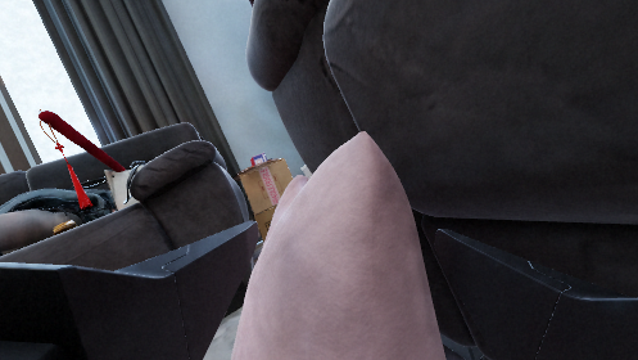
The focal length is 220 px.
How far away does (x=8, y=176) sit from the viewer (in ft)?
3.400

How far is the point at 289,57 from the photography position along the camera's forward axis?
0.263 m

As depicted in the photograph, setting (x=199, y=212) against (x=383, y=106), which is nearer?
(x=383, y=106)

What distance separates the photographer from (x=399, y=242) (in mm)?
78

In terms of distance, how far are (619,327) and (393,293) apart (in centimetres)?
4.9

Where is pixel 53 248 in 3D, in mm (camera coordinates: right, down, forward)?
(-694, 180, 582)

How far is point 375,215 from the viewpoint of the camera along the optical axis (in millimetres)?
75

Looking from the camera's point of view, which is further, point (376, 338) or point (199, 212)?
point (199, 212)

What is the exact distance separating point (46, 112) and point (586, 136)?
3.198ft

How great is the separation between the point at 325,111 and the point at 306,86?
4.5 cm

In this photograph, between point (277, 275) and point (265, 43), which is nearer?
point (277, 275)

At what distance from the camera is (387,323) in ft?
0.250

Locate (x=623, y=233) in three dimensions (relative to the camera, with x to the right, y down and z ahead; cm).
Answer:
(14.0, 2.5, 9.8)

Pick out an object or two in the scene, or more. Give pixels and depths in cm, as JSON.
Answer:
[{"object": "cream bag", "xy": [121, 198], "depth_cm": 78.6}, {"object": "cardboard box", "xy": [271, 178], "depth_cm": 100.9}]

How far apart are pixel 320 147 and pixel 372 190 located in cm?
23.3

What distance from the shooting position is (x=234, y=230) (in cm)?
9.0

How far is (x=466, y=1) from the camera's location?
0.089 metres

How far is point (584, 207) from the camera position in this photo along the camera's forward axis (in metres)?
0.094
